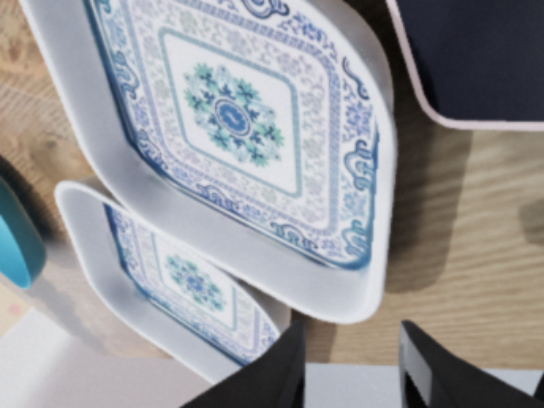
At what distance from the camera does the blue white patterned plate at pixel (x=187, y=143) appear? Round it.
The estimated depth of the blue white patterned plate at pixel (x=187, y=143) from the camera is 27 centimeters.
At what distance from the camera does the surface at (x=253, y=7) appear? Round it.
The estimated depth of the surface at (x=253, y=7) from the camera is 20 centimeters.
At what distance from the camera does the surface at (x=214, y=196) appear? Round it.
The estimated depth of the surface at (x=214, y=196) from the camera is 29 centimeters.
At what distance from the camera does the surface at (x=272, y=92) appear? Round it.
The estimated depth of the surface at (x=272, y=92) from the camera is 22 centimeters.
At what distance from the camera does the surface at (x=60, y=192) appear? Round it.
The estimated depth of the surface at (x=60, y=192) from the camera is 34 centimeters.
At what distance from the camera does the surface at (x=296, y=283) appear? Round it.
The estimated depth of the surface at (x=296, y=283) from the camera is 27 centimeters.
